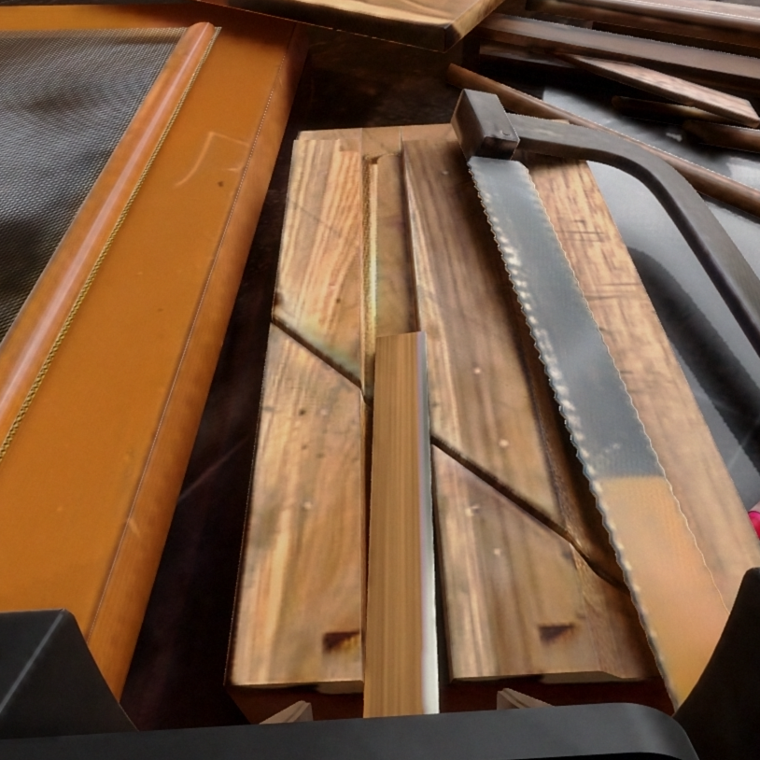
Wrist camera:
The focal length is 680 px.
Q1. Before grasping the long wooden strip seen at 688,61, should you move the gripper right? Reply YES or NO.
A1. YES.

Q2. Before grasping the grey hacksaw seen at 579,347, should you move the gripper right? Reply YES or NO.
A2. YES.

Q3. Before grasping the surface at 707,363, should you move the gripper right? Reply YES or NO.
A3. YES.

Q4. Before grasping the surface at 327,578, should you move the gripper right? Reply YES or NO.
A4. NO.

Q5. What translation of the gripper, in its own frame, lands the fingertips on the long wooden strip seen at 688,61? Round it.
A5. Move 8 in to the right, 5 in up and 14 in forward.

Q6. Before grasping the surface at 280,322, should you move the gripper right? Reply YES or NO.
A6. NO.

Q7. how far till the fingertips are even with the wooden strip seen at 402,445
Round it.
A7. About 3 in, forward only.

